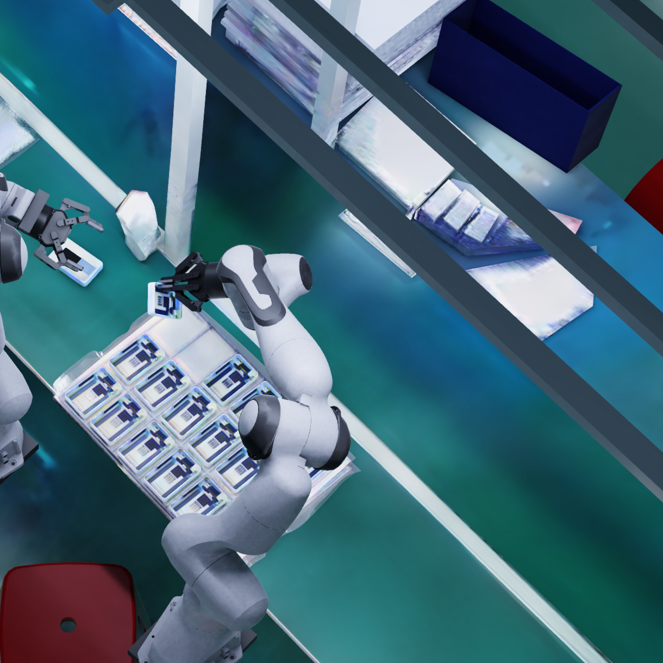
line length the dark blue bin @ column 494, row 48 to the metal upright post @ column 182, row 147: 0.98 m
distance from camera to the point at column 255, row 107: 3.64 m
the dark blue bin @ column 494, row 48 range from camera: 5.02 m
